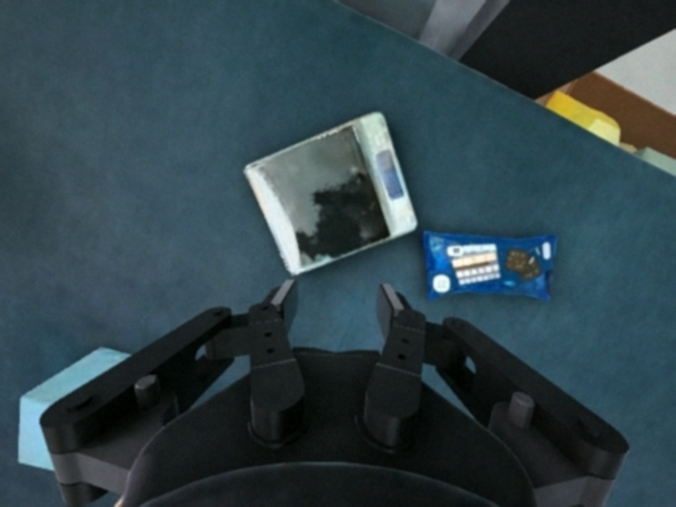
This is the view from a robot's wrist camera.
Prompt: How far are the kitchen scale at column 333, row 209 and the point at column 114, row 122 from each other?
Response: 20.5 centimeters.

Prompt: How far does the point at column 609, row 318 sit from the point at column 97, row 372?
Response: 51.0 centimeters.

Prompt: Can you measure the point at column 141, row 202 to the point at column 66, row 376?
Response: 17.0 centimeters.

Prompt: Find out if the point at column 141, row 202 is farther than 50 centimeters from the camera
Response: No.

Prompt: When you look at this photo, can you tell me which of the two, the point at column 609, row 318 or the kitchen scale at column 333, row 209, is positioned farther away from the camera that took it?
Response: The point at column 609, row 318.

Prompt: Depth to the point at column 89, row 126, please.
Response: 20.7 centimeters.

Prompt: What depth would a depth sensor at the camera report for the point at column 549, row 251?
Response: 21.4 centimeters.

Prompt: Depth to the point at column 66, row 376, please.
Response: 21.4 centimeters.

